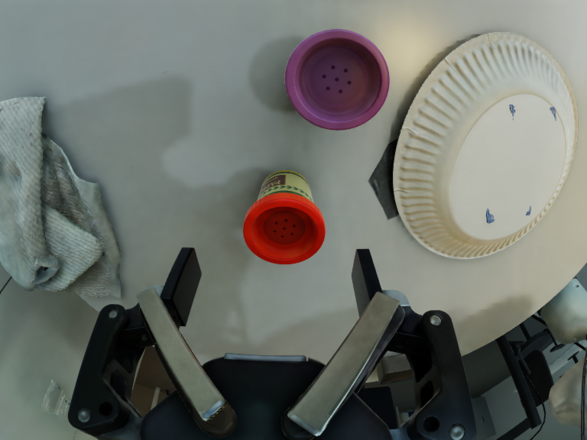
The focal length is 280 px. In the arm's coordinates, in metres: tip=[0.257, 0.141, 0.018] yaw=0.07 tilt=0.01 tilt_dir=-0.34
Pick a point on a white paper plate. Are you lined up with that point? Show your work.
White paper plate: pixel (471, 166)
Where the gripper would land: (276, 225)
Offset right in the picture ≈ 0.146 m
Offset up in the picture ≈ 0.034 m
Picture right, in the arm's axes = (cos(yaw), sin(yaw)) = (cos(0.07), sin(0.07)) = (0.998, 0.070)
Picture up, in the arm's axes = (-sin(yaw), cos(yaw)) = (-0.070, 0.998)
Move = offset right · picture right + offset up · picture up = 0.146 · (0.998, 0.070) + 0.034 · (-0.070, 0.998) = (0.143, 0.044) m
Target = tip + move = (0.257, 0.141) + (0.143, 0.044) = (0.400, 0.185) m
Distance to move = √(0.143² + 0.044²) = 0.150 m
Lined up (within 0.02 m)? 0.150 ≥ 0.02, so no
